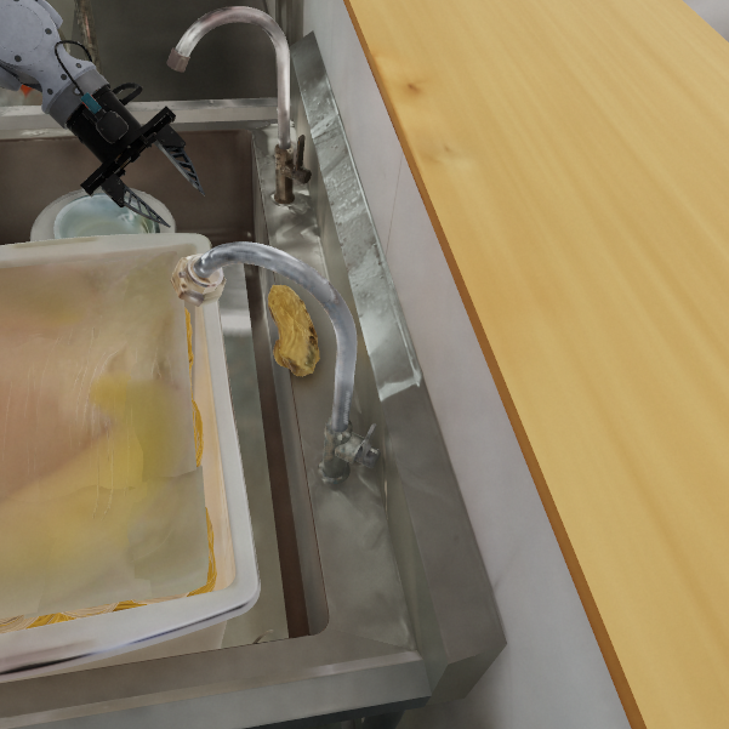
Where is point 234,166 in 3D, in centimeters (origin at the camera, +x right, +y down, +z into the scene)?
(-23.7, -36.0, 123.8)

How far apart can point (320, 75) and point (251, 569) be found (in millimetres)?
773

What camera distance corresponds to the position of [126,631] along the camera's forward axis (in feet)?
1.954

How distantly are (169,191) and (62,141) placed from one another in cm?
19.7

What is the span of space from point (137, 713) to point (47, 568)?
159 millimetres

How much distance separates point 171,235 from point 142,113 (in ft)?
1.287

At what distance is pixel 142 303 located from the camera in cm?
86.1

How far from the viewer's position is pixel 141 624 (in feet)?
1.970

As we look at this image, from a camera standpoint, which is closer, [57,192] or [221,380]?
[221,380]

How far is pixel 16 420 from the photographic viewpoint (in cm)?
73.6

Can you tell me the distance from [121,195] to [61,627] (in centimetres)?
47.6

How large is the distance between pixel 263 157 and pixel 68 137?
0.331 m

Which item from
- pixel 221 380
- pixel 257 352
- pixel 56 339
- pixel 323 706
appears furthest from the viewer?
pixel 257 352

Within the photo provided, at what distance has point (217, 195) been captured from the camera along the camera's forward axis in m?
1.277

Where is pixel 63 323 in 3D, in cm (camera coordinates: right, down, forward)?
(-37.1, -5.1, 83.9)

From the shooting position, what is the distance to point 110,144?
0.785 meters

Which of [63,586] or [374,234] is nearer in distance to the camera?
[63,586]

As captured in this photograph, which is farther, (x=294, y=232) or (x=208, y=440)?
(x=294, y=232)

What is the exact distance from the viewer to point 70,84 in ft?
2.485

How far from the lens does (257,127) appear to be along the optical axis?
3.908 feet

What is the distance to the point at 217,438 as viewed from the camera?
0.732m

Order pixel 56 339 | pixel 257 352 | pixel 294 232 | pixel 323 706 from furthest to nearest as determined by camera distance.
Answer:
pixel 257 352
pixel 294 232
pixel 56 339
pixel 323 706

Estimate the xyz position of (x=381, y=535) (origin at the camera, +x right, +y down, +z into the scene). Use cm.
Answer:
(1.7, 17.9, 74.2)
